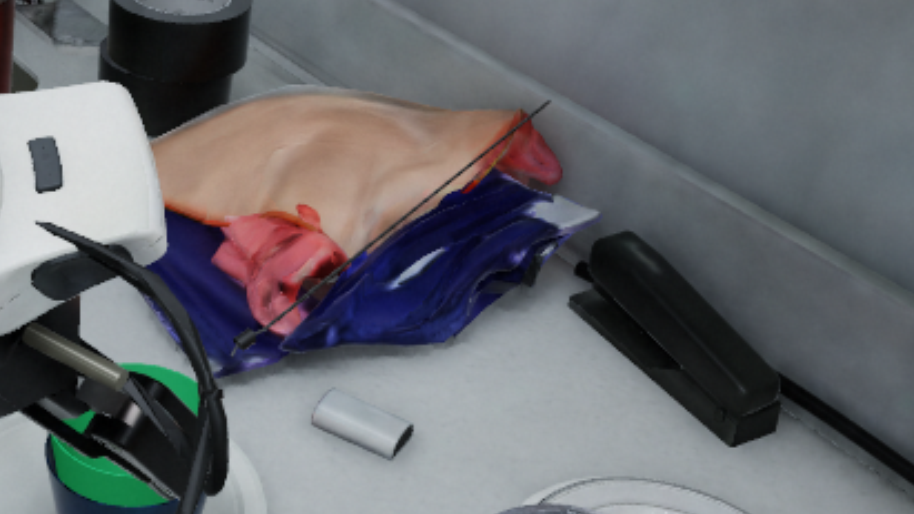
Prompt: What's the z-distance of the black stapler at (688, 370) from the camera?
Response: 33 inches.

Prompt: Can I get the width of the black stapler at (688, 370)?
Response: 2 inches.

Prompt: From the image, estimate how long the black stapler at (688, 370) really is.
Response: 6 inches.

